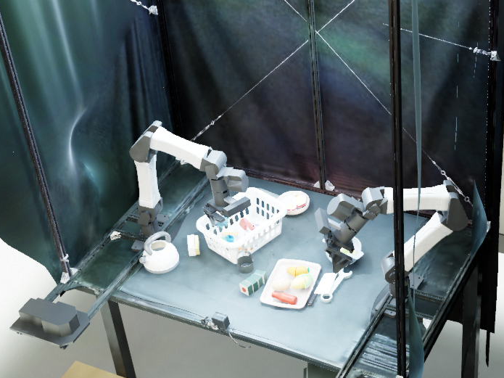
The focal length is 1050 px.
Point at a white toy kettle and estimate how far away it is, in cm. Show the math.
Position in the image: (162, 252)
Endpoints: (149, 237), (166, 272)
Size in the image = sqrt((166 - 149)^2 + (272 - 237)^2) = 39 px
Physical size: about 13.5 cm
Depth = focal length * physical size / size in the image = 1050 * 13.5 / 39 = 363.5 cm
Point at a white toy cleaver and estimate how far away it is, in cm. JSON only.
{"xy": [326, 282], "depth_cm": 337.4}
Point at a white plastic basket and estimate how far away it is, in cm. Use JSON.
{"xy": [270, 230], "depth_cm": 354.3}
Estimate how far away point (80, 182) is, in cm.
355.3
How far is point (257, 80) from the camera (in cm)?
362.9
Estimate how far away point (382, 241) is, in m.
3.516
